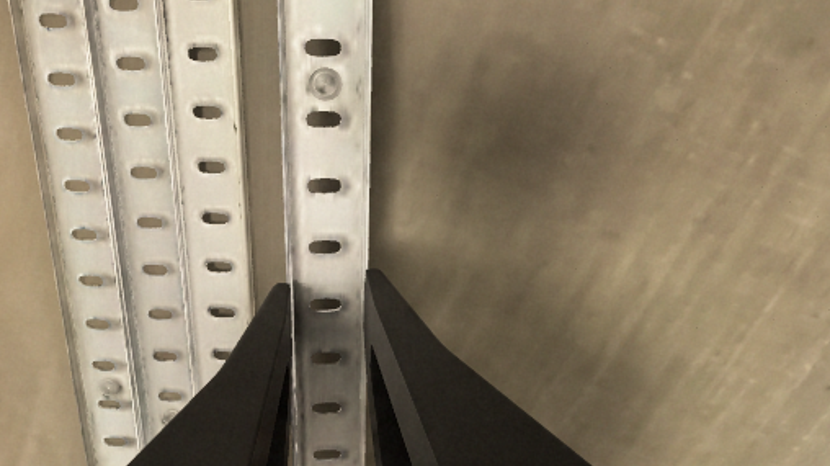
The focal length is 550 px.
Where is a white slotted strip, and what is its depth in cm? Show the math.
Pixel: (339, 15)
Endpoints: (282, 176), (369, 176)
Size in the image = 369 - 282 = 87 px
Actual size ~ 1.6 cm
Depth = focal length * actual size / size in the image = 550 * 1.6 / 87 = 10.1 cm
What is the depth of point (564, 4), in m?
0.117
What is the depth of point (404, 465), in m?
0.092
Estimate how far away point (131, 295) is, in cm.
14.3
